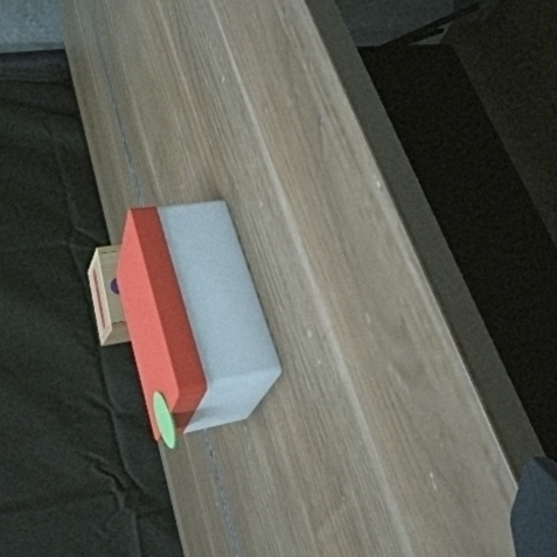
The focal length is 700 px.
What's the range from the camera to the green disc at [164, 415]?
1) 0.297 m
2) 0.527 m
3) 1.653 m
4) 0.933 m

2)

What's the range from the camera to the spot at [12, 360]?
1) 1.776 m
2) 0.542 m
3) 0.981 m
4) 0.299 m

3)

What's the range from the camera to the spot at [289, 529]?
1) 1.122 m
2) 0.554 m

2)

What's the range from the camera to the spot at [158, 382]?
1) 0.536 m
2) 1.534 m
3) 0.907 m

1)

What's the range from the camera to the spot at [521, 514]?
1) 0.111 m
2) 0.065 m
3) 0.038 m
4) 0.023 m

1)

